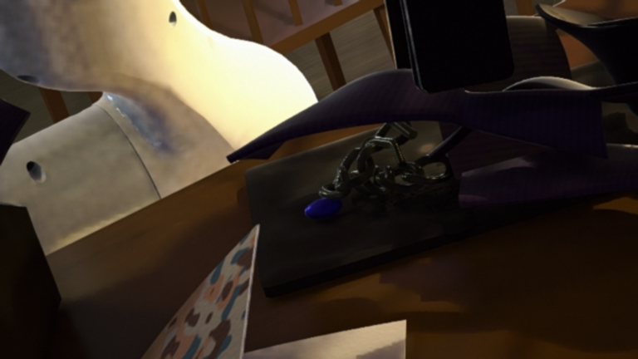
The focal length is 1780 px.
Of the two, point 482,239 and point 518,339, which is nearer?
point 518,339

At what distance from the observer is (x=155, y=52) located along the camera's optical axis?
1004 millimetres

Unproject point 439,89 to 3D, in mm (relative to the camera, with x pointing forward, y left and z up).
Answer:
(390, -26, 20)

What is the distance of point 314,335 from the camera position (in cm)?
39.8

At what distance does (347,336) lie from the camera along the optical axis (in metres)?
0.388

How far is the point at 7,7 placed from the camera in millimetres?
962

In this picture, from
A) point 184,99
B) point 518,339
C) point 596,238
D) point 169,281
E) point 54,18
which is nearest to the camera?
point 518,339

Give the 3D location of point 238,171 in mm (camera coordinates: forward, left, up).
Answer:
(479, 22, 2)

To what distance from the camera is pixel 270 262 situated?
424mm

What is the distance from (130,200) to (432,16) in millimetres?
671

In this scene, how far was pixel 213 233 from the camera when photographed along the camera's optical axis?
1.486 ft

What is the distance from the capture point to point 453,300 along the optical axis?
0.393 meters

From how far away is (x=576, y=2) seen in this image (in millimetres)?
508

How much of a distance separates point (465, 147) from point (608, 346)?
0.075 metres

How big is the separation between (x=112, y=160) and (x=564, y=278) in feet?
2.236

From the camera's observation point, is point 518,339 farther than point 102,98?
No

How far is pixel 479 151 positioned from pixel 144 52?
599 mm
